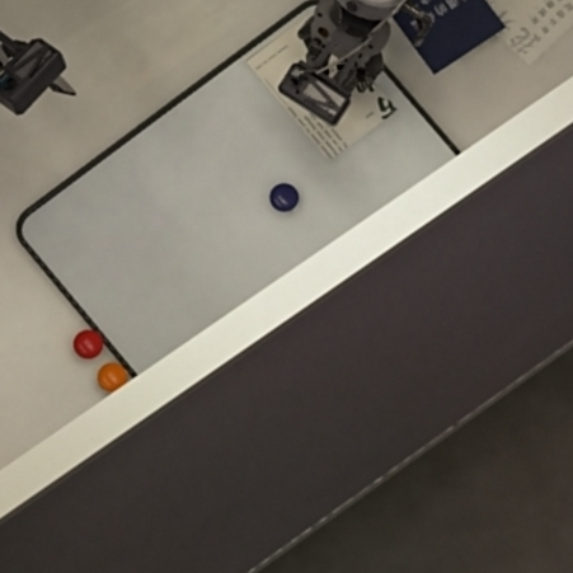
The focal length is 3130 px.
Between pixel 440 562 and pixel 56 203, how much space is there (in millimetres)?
910

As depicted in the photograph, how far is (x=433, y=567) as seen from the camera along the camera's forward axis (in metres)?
3.891

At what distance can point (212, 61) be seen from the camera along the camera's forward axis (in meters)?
3.273

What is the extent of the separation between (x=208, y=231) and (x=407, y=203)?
96.5 cm

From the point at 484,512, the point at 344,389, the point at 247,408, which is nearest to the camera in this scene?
the point at 247,408

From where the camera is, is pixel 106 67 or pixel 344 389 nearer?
pixel 344 389

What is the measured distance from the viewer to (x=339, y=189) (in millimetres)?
3238

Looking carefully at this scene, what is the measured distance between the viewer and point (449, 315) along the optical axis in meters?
2.674

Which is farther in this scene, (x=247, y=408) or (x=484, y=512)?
(x=484, y=512)

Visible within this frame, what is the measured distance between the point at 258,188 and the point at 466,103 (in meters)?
0.240

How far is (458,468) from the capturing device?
3.929 metres

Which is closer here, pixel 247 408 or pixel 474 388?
pixel 247 408

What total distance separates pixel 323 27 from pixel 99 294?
355 millimetres

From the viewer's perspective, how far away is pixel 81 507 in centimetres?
235.1

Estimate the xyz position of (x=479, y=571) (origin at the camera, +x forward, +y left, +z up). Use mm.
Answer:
(3894, -240, -354)

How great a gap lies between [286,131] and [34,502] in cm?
109.0

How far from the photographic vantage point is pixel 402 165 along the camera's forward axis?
325.0cm

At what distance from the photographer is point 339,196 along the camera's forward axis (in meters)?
3.236

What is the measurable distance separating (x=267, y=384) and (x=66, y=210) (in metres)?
0.845

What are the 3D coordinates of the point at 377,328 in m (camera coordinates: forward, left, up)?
(2.509, -0.073, -0.034)

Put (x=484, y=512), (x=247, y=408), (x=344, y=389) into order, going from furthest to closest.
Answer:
(x=484, y=512)
(x=344, y=389)
(x=247, y=408)

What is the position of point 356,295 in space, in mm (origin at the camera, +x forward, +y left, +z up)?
(2337, -52, -7)

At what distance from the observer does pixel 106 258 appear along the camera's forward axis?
320.1 centimetres
